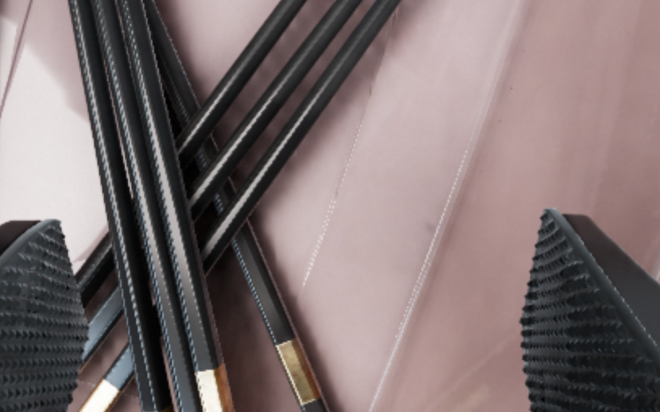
> How far are point 274,156 and the black chopstick seen at 282,341 from each other in m? Number only.
0.054
> distance camera the black chopstick seen at 282,341
(Unit: m) Number only.
0.211
> What depth would a depth sensor at the camera report for point 274,156 in m? Number only.
0.195
